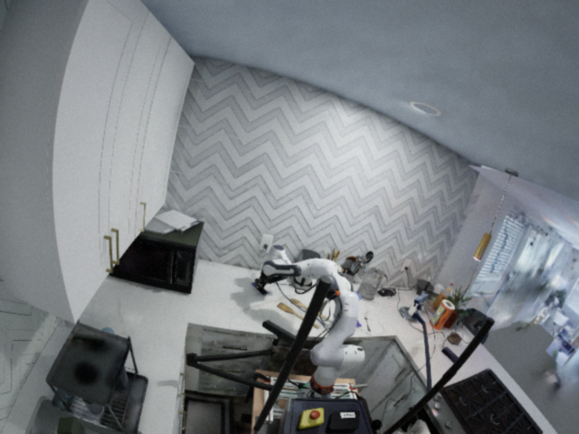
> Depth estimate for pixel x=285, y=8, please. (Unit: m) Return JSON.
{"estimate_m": 0.51}
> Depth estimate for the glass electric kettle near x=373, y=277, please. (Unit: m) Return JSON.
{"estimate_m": 1.77}
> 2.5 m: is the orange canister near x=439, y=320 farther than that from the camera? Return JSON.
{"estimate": false}
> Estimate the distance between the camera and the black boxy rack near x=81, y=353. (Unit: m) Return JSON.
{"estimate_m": 0.53}
